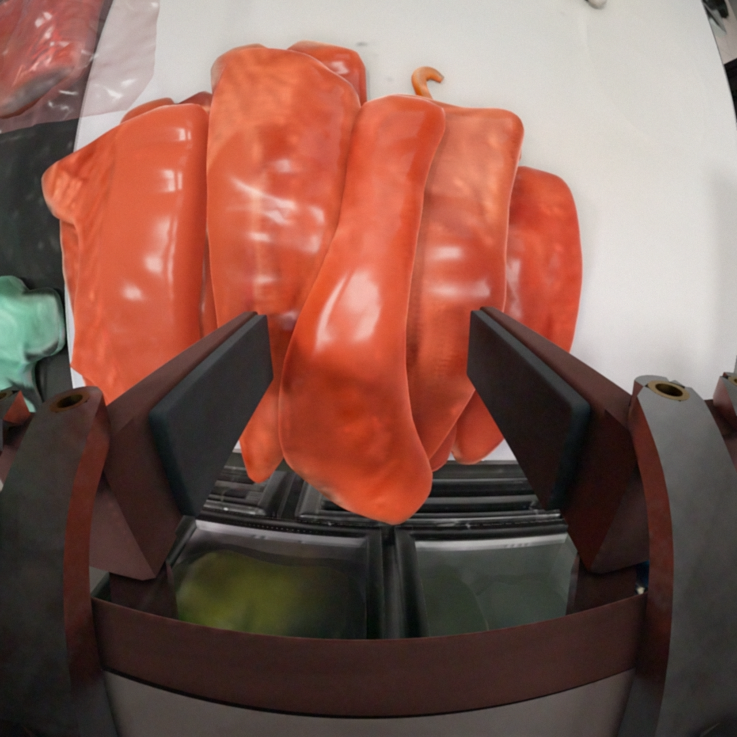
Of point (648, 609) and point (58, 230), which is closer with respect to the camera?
point (648, 609)

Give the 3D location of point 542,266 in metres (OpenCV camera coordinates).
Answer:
(0.068, -0.040, 0.134)

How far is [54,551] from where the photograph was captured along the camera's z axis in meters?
0.02

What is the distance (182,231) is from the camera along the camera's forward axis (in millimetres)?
124

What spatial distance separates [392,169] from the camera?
99 millimetres

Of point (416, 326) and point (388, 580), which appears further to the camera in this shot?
point (388, 580)

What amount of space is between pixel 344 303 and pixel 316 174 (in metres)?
0.04

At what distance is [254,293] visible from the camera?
0.11 m

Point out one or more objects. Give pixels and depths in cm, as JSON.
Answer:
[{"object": "salmon fillet", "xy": [337, 325], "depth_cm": 9.8}]

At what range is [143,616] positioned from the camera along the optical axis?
0.02 meters

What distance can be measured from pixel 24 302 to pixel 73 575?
0.21 m

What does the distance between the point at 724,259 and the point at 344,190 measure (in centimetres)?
22.2

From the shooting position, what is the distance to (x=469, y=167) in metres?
0.12

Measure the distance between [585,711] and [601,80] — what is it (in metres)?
0.23

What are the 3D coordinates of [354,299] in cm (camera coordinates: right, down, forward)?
(-0.4, -1.8, 9.8)

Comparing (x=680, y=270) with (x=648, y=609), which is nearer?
(x=648, y=609)

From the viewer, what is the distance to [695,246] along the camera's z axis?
14.8cm

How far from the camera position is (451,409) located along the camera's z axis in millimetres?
138
